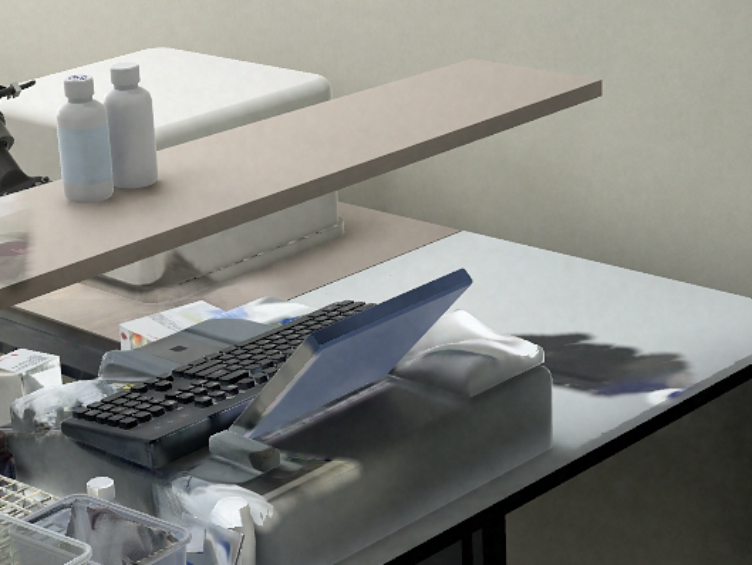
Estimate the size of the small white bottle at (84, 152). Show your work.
Actual size ≈ 9.6 cm
Endpoints: (80, 98), (89, 203)
Size in pixels = √((89 - 80)² + (203 - 98)²) = 105 px
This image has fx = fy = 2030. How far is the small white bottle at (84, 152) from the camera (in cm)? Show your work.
Depth = focal length · actual size / size in pixels = 2030 · 9.6 / 105 = 185.6 cm
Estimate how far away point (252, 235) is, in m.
2.868
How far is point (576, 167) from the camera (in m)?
2.809
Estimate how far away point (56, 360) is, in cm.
234.5
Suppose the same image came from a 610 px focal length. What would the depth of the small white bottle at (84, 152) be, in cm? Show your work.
Depth = focal length · actual size / size in pixels = 610 · 9.6 / 105 = 55.8 cm
